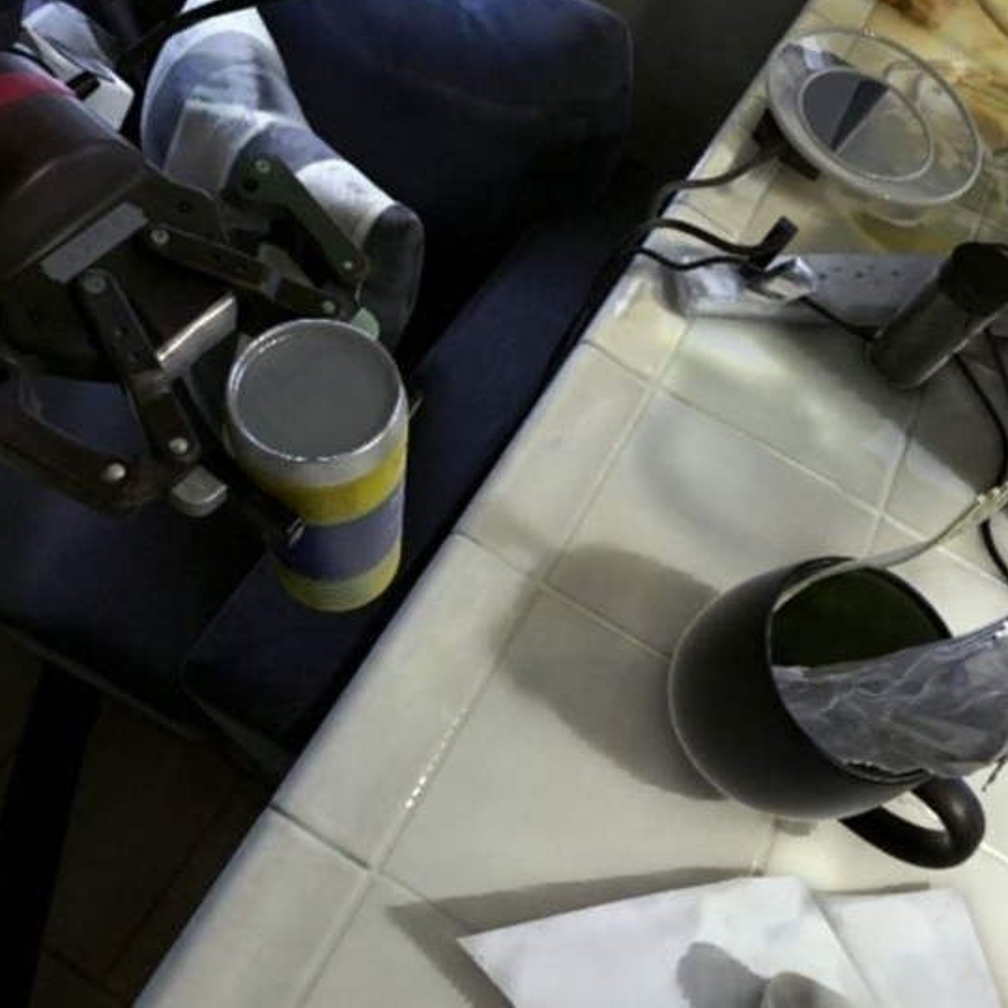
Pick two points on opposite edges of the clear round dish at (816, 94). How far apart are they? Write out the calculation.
Real size ≈ 17.7 cm
Edges: (773, 48), (972, 181)
Size in the image = √((972 - 773)² + (181 - 48)²) = 239 px
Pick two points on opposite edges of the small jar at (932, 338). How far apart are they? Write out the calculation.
Real size ≈ 4.3 cm
Edges: (900, 308), (951, 356)
Size in the image = √((951 - 900)² + (356 - 308)²) = 70 px
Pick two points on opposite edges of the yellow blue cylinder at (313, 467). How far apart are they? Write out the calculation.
Real size ≈ 4.8 cm
Edges: (260, 487), (407, 434)
Size in the image = √((407 - 260)² + (487 - 434)²) = 156 px
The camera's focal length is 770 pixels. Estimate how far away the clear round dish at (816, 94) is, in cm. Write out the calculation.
Depth = focal length × real size / size in the image = 770 × 17.7 / 239 = 57.0 cm
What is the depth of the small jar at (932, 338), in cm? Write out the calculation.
Depth = focal length × real size / size in the image = 770 × 4.3 / 70 = 47.3 cm
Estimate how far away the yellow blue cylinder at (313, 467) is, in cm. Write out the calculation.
Depth = focal length × real size / size in the image = 770 × 4.8 / 156 = 23.7 cm
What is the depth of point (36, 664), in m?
1.197
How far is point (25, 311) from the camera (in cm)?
23.6
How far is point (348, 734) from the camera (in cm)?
35.0
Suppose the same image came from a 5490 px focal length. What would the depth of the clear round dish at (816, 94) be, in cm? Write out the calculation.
Depth = focal length × real size / size in the image = 5490 × 17.7 / 239 = 406.6 cm
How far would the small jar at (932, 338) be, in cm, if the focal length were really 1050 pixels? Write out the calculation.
Depth = focal length × real size / size in the image = 1050 × 4.3 / 70 = 64.5 cm
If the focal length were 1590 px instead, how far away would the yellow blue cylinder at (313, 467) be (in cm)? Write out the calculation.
Depth = focal length × real size / size in the image = 1590 × 4.8 / 156 = 48.9 cm
